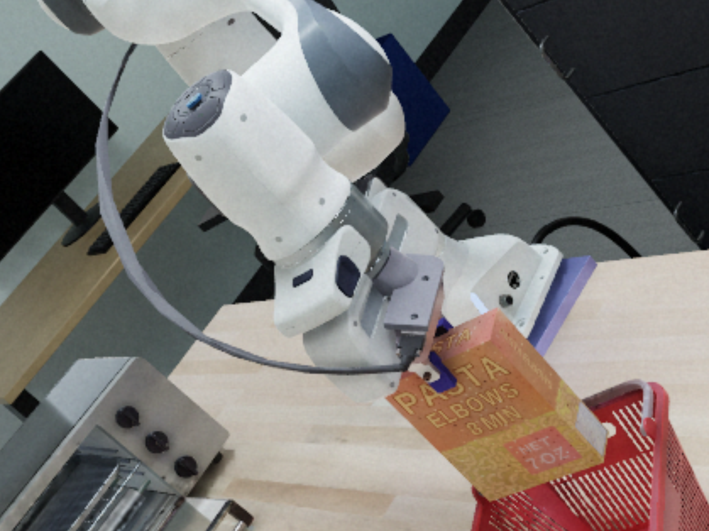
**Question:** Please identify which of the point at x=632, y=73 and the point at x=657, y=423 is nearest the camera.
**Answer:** the point at x=657, y=423

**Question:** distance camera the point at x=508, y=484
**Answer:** 1.10 metres

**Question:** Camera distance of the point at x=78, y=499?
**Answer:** 1.90 metres

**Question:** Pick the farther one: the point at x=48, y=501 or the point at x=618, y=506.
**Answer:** the point at x=48, y=501

